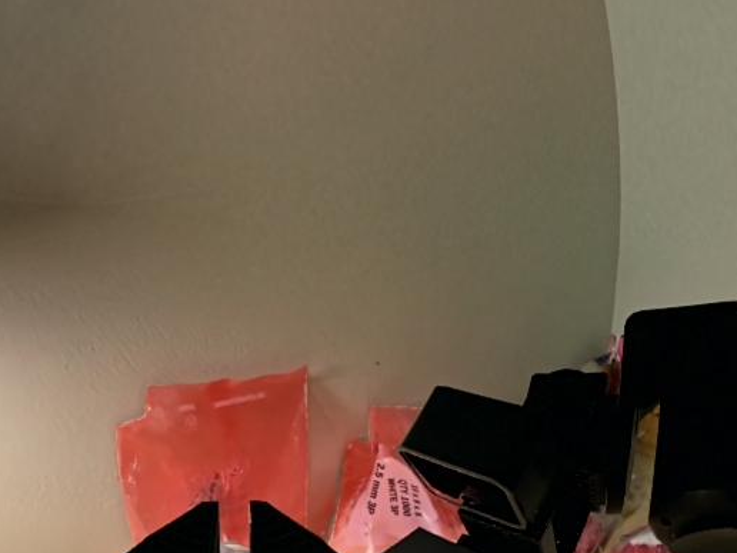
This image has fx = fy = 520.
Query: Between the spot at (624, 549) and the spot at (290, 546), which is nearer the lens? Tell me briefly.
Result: The spot at (290, 546) is nearer the lens.
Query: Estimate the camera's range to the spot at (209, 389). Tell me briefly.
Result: Looks like 14.8 inches.
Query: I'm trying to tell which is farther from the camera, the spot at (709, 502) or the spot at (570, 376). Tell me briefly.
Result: The spot at (570, 376), it's more distant.
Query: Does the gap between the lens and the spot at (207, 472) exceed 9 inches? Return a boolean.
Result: true
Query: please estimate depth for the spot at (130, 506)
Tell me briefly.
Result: That's 13.7 inches.
